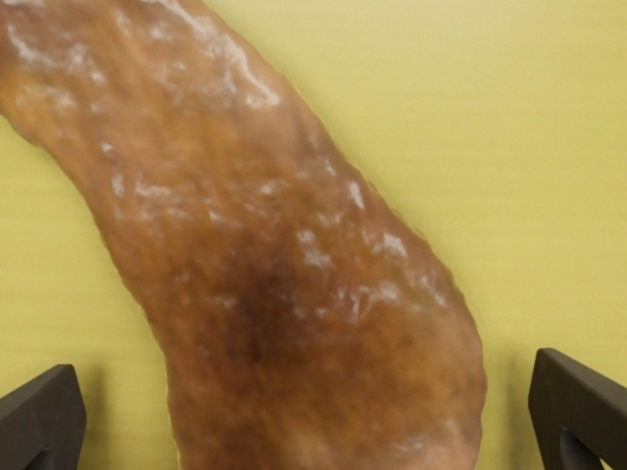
[request] Give me the range from the camera to the spot at [122, 322]. Roughly is fine. Answer in a sentence.
[reply] In this image, the depth of the spot at [122, 322] is roughly 13 cm.
[request] distance from camera to the steak at [185, 190]? Roughly is fine. Answer in a sentence.
[reply] The steak at [185, 190] has a depth from the camera of 11 cm.
[request] Does the camera see the spot at [126, 421] at a greater distance than the spot at [311, 220]? (yes/no)
[reply] Yes
